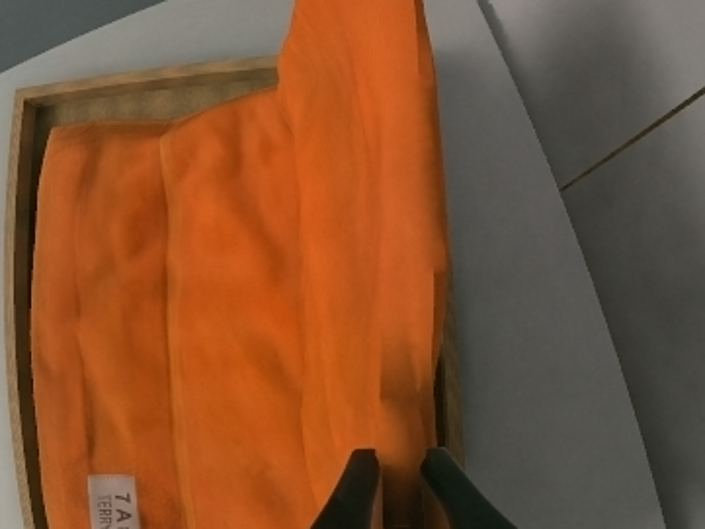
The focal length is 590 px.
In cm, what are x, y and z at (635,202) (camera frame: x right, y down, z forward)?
(14.8, -3.2, 28.3)

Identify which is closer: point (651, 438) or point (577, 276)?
point (577, 276)

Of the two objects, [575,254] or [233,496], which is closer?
[233,496]

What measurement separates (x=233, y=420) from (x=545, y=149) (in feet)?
0.855

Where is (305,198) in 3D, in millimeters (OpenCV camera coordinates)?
(-16, -23, 205)

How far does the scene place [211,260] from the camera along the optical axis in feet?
1.038

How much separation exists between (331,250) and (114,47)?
27.2 cm

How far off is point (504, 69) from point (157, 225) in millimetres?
235

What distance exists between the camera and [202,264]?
0.320 meters

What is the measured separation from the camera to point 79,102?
1.147 ft

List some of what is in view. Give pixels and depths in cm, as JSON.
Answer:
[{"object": "wooden tray", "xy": [36, 528], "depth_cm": 31.0}]

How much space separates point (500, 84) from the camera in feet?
1.157

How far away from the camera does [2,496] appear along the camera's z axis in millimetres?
334

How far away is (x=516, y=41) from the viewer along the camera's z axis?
0.353 metres

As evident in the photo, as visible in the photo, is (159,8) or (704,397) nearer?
(704,397)

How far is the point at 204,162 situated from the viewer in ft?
1.045

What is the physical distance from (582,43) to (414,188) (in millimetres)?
201

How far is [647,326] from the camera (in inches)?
12.68
